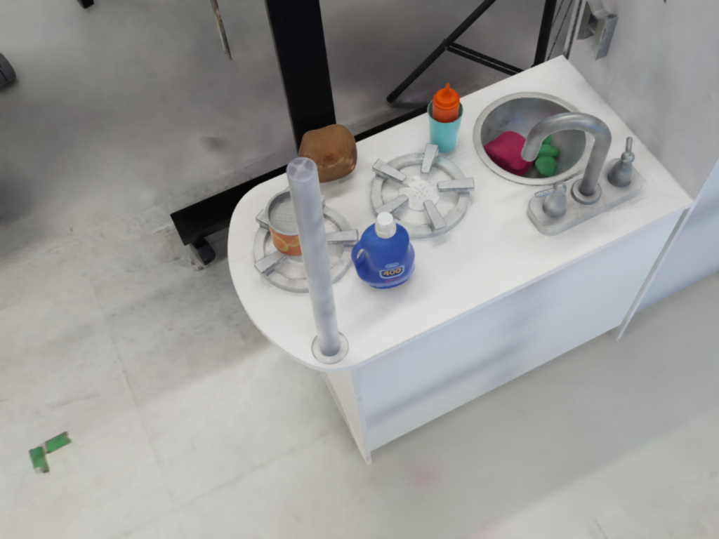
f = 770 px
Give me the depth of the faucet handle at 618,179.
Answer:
989 millimeters
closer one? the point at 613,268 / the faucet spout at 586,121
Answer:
The faucet spout at 586,121
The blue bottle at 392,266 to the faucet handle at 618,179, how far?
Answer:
327 millimeters
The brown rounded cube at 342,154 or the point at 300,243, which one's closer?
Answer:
The point at 300,243
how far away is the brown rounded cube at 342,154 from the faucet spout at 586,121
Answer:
306 millimeters
